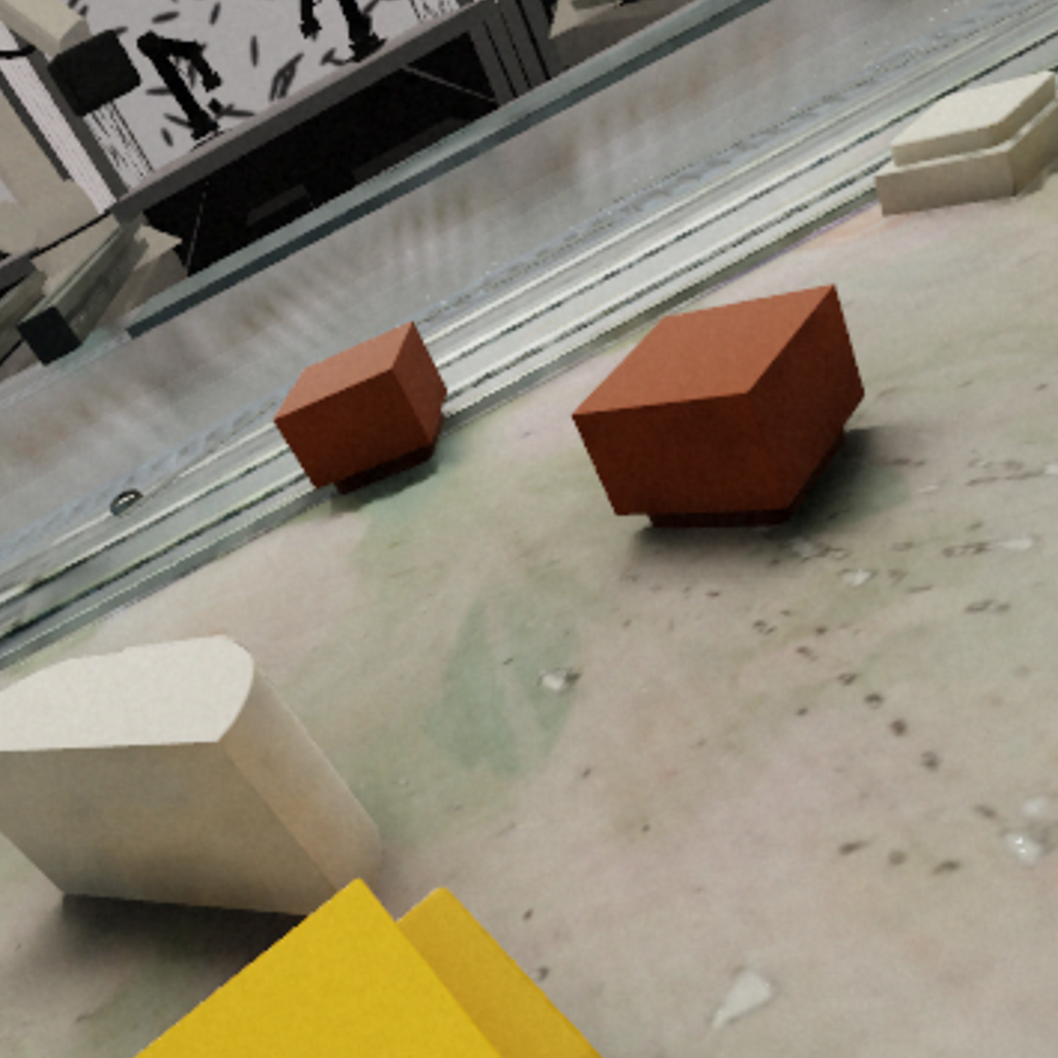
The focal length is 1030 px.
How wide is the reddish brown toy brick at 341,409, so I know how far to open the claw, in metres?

0.043 m

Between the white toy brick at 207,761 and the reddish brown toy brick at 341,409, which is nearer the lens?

the white toy brick

